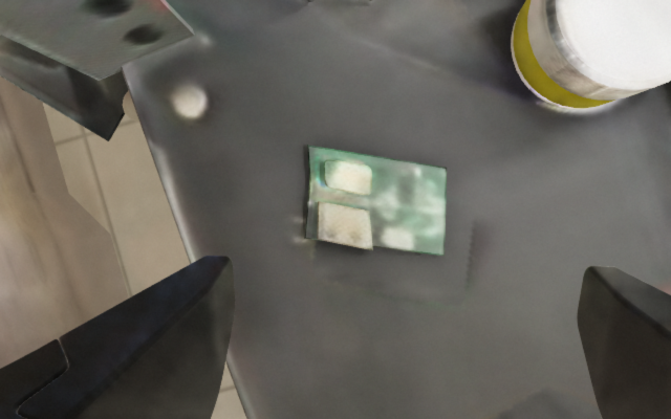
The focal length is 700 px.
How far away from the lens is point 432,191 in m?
0.185

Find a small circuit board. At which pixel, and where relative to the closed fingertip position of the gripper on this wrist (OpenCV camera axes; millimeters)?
[407, 195], offset (8, -17, 75)

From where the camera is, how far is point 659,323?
8.3cm

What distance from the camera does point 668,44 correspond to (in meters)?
0.142

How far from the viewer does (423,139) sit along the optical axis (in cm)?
18.7

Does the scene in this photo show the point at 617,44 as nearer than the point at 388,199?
Yes

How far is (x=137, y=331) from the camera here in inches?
3.10

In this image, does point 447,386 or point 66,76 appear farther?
point 66,76

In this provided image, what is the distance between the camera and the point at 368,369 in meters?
0.189

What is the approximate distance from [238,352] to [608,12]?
12.4 cm

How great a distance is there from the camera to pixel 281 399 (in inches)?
7.50

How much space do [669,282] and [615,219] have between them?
22 mm

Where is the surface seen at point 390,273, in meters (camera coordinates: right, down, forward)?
(0.015, 0.017, 0.188)

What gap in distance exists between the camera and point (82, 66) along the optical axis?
7.03 inches

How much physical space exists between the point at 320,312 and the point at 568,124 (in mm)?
84

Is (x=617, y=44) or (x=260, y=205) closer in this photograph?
(x=617, y=44)

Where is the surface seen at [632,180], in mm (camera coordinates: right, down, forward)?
(79, -8, 185)

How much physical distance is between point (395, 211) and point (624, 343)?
0.099 m
